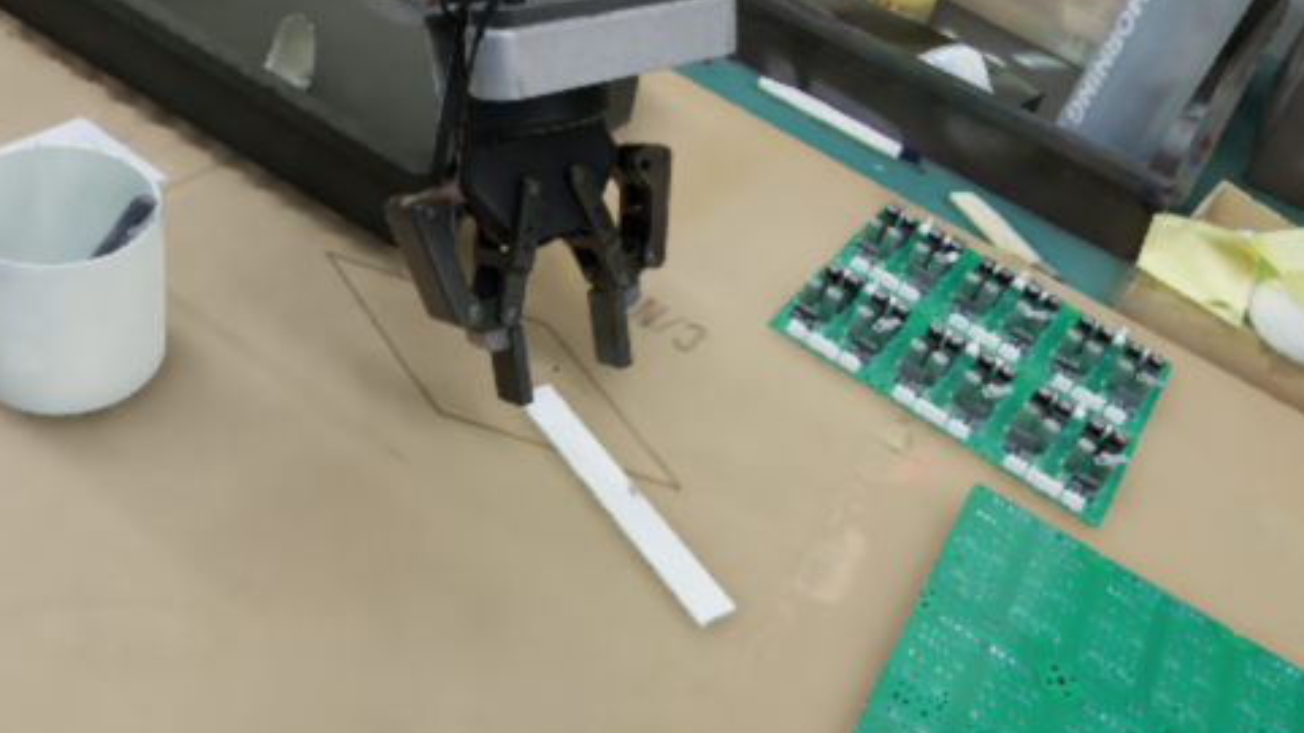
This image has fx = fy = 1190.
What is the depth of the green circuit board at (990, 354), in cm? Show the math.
Physical span ≈ 20.8 cm
Opposite edges: (833, 257), (1135, 444)
Span in the image = √((1135 - 833)² + (444 - 257)²) = 355 px
Depth = focal length · physical span / span in the image = 1190 · 20.8 / 355 = 69.7 cm
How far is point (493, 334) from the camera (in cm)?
52.5
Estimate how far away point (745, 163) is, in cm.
80.8
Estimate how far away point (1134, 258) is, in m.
0.849
